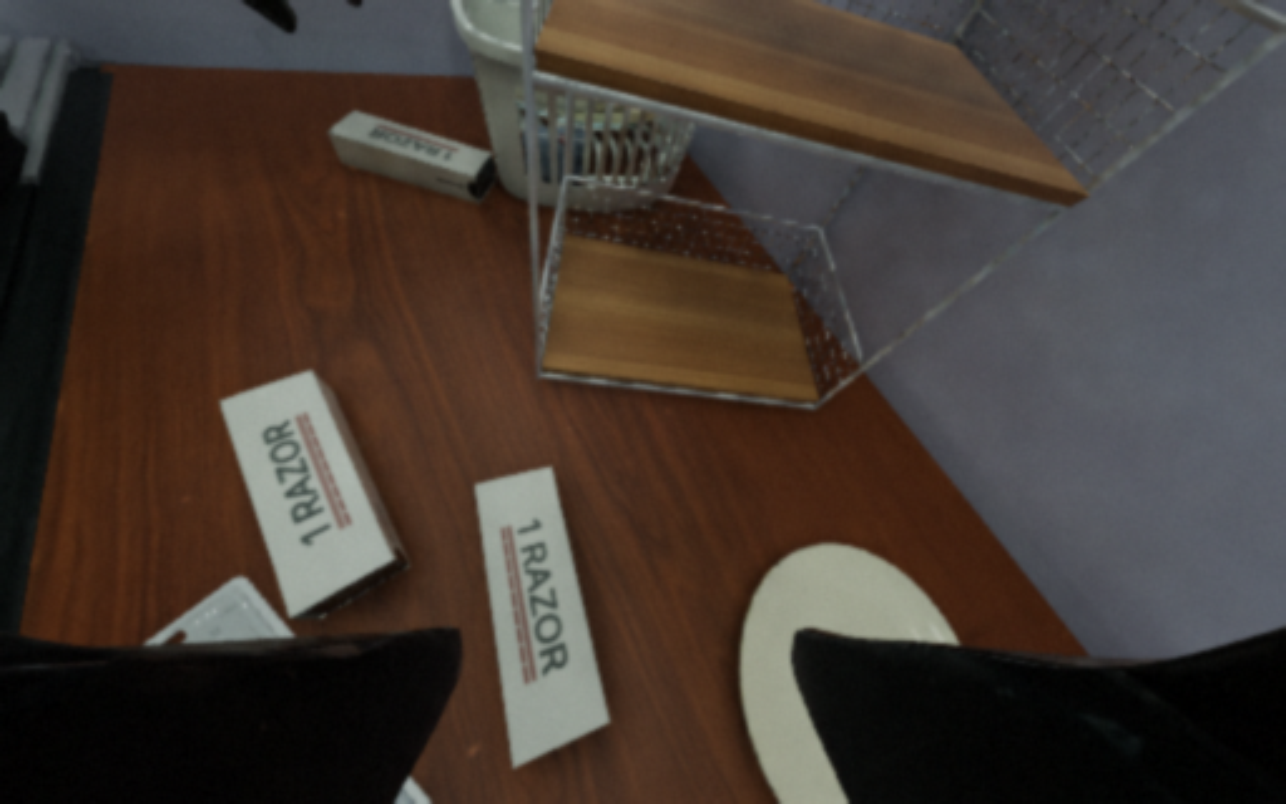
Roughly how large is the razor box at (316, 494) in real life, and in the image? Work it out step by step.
Physical size: about 16.9 cm
Opposite edges: (278, 379), (352, 600)
Size in the image = sqrt((352 - 278)^2 + (600 - 379)^2) = 233 px
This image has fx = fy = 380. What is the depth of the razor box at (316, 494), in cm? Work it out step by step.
Depth = focal length * physical size / size in the image = 380 * 16.9 / 233 = 27.6 cm
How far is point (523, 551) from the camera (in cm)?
25.9
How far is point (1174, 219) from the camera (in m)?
0.24
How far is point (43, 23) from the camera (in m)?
0.43
